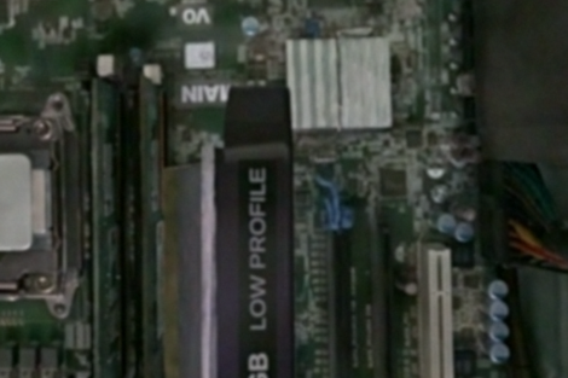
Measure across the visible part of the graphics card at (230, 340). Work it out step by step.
True size ≈ 1.6 cm
Opposite edges: (164, 340), (294, 340)
Apparent size = 294 - 164 = 130 px
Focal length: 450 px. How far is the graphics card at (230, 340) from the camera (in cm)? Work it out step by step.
Depth = focal length × true size / apparent size = 450 × 1.6 / 130 = 5.5 cm
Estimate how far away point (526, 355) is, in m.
0.194
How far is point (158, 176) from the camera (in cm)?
19.8
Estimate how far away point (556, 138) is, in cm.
13.7
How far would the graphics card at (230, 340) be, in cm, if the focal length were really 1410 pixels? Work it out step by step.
Depth = focal length × true size / apparent size = 1410 × 1.6 / 130 = 17.4 cm
